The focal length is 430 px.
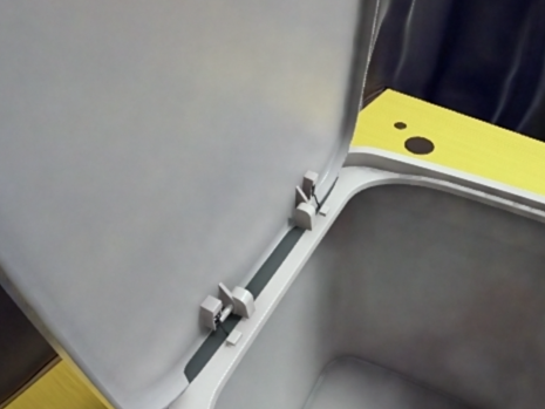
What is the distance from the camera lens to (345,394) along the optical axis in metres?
0.456

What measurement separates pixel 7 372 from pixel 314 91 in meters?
0.444

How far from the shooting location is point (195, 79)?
0.134m

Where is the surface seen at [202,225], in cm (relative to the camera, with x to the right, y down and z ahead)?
(-2.4, 0.7, 17.5)

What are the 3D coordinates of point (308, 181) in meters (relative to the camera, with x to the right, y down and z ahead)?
(0.026, -0.015, 0.254)

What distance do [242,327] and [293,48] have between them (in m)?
0.135

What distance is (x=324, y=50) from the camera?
20.6cm

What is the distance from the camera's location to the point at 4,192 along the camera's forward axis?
0.099 meters

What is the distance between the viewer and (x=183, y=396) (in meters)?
0.201

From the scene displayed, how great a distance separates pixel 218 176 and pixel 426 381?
1.268 ft

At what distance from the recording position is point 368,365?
18.64 inches

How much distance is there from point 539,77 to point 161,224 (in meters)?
1.138

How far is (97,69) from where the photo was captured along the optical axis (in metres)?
0.105

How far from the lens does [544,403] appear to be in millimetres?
314

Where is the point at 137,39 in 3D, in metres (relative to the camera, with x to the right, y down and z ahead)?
(-0.030, -0.041, 0.110)

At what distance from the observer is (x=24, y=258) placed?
11.0 centimetres
